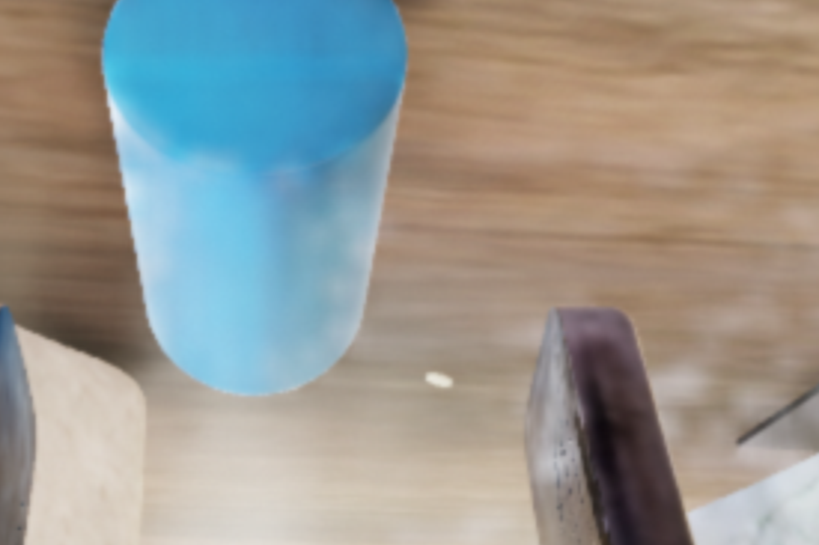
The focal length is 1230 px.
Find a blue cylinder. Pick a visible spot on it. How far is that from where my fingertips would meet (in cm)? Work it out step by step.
Where the fingertips would meet: pixel (277, 349), depth ≈ 11.8 cm
Blue cylinder: pixel (296, 165), depth ≈ 11.5 cm
Forward = object depth − fingertip depth = 11.5 − 11.8 = -0.3 cm
Right of the fingertips ≈ 0.2 cm
Down from the fingertips ≈ -1.8 cm
Straight-line distance = √(forward² + right² + down²) = √((-0.3)² + 0.2² + (-1.8)²) = 1.8 cm
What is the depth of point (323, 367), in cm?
16.3
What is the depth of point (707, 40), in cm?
14.8
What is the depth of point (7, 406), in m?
0.11
